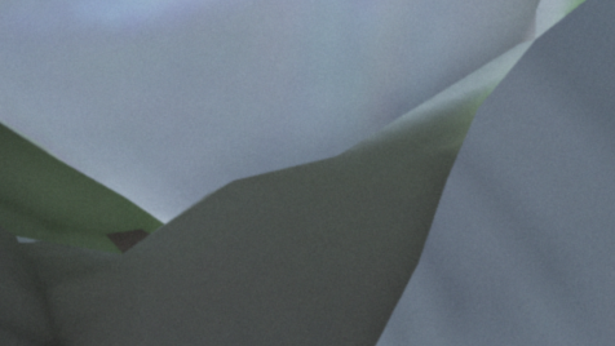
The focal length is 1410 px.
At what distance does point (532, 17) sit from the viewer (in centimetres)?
19.5

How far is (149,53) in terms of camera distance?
0.266 m

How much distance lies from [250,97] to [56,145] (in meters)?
0.076

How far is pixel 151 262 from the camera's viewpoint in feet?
0.933

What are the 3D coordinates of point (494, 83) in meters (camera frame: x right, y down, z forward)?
(0.027, -0.013, 0.205)

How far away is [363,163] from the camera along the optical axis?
0.765 feet

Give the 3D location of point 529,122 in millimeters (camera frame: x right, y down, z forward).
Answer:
(28, -6, 178)

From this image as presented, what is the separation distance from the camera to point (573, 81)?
16.9 centimetres

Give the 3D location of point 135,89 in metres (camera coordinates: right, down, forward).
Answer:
(-0.034, -0.016, 0.277)

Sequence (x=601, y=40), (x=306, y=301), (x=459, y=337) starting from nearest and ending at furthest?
1. (x=601, y=40)
2. (x=459, y=337)
3. (x=306, y=301)

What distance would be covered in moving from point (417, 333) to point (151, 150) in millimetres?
100

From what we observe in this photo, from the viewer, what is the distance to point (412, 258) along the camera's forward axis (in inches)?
8.57

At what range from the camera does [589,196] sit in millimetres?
170

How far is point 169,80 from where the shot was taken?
0.270 meters

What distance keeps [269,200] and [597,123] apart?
93mm

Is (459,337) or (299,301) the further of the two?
(299,301)

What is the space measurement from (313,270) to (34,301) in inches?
3.89

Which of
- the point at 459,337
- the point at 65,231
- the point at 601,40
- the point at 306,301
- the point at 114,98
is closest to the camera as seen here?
the point at 601,40

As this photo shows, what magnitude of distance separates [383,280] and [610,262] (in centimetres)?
5.9

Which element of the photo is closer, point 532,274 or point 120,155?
point 532,274

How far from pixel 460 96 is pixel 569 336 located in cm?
4.8

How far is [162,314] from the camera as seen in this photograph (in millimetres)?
280

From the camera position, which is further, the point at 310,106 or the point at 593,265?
the point at 310,106
